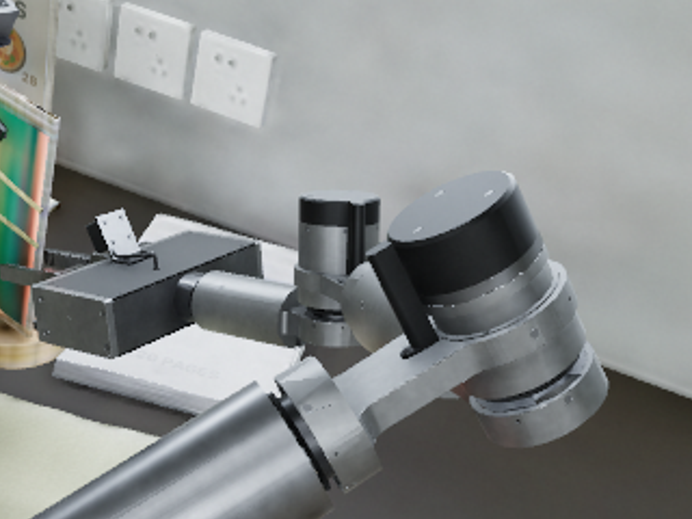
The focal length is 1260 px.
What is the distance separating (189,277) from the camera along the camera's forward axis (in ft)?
2.994

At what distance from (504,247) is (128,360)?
29.40 inches

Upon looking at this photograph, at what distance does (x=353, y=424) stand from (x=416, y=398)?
32 mm

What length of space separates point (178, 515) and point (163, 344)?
743mm

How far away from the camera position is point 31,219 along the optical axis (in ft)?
3.334

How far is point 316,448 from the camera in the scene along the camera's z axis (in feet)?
1.755

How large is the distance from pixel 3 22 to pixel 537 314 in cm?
69.6

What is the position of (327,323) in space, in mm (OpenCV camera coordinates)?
(-12, 42, 820)

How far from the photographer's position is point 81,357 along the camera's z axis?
1.209 metres

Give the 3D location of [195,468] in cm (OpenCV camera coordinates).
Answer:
(-6.1, 8.5, 52.0)

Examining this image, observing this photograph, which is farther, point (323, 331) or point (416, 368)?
point (323, 331)

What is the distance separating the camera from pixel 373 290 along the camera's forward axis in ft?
2.340

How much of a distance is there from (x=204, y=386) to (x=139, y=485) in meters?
0.688

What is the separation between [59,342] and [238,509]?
0.418 m

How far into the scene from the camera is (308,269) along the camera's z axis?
0.820 meters

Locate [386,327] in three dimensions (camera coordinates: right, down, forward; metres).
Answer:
(0.022, 0.037, 0.684)

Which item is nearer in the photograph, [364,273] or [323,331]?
[364,273]

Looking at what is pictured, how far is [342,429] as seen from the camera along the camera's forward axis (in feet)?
1.733

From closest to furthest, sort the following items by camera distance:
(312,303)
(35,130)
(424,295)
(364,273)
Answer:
(424,295) < (364,273) < (312,303) < (35,130)

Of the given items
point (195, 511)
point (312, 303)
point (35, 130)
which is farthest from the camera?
point (35, 130)

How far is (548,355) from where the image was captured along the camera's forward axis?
548 millimetres

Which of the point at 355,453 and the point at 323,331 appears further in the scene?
the point at 323,331

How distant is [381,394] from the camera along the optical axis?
0.540 meters
